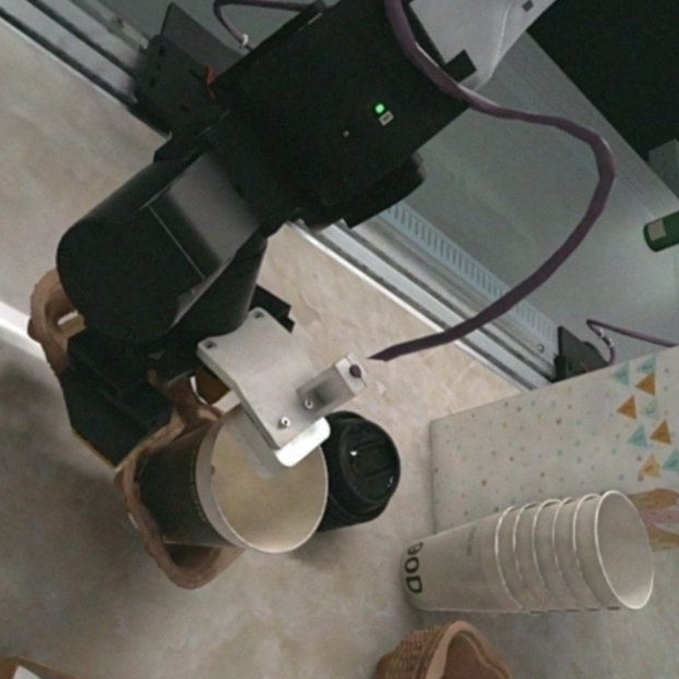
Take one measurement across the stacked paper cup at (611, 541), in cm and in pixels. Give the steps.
True size ≈ 8.9 cm
Edge pixels: (600, 496), (628, 608)
Apparent size = √((628 - 600)² + (608 - 496)²) = 115 px
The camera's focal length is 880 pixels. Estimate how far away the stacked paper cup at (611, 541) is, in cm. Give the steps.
Distance from the camera = focal length · true size / apparent size = 880 · 8.9 / 115 = 68.1 cm
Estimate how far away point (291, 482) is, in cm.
54.3
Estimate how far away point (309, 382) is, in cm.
45.3
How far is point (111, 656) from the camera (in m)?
0.559
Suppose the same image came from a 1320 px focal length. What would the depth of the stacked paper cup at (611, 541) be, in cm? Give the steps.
Distance from the camera = focal length · true size / apparent size = 1320 · 8.9 / 115 = 102.2 cm
